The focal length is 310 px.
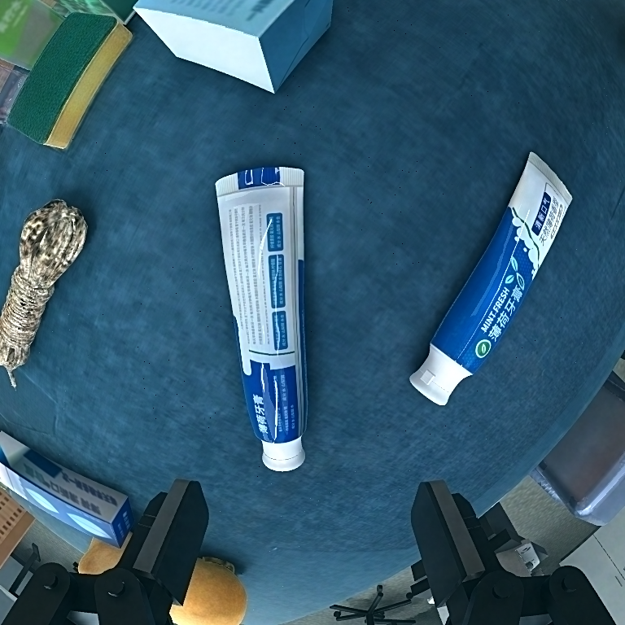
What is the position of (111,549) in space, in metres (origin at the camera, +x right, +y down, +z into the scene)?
(-0.231, 0.272, 0.227)

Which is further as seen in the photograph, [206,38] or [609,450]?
[609,450]

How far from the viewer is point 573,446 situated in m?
0.350

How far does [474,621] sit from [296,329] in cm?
16.3

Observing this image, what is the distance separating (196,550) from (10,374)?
288mm

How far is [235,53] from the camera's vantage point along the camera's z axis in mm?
121

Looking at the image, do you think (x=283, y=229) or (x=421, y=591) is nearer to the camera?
(x=283, y=229)

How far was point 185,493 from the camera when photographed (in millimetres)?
74

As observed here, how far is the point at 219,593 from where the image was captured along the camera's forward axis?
230 mm

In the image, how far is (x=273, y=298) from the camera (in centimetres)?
17.4

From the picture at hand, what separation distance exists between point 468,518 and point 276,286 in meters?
0.145

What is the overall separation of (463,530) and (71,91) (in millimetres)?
308

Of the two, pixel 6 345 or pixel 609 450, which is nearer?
pixel 6 345

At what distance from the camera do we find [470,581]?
0.155 ft

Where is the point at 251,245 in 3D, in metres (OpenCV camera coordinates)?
(-0.035, -0.038, 0.169)

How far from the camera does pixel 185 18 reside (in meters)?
0.092

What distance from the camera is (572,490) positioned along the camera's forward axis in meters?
0.303

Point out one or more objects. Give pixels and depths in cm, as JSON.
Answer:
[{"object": "toothpaste tube", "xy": [548, 205], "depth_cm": 16.2}]
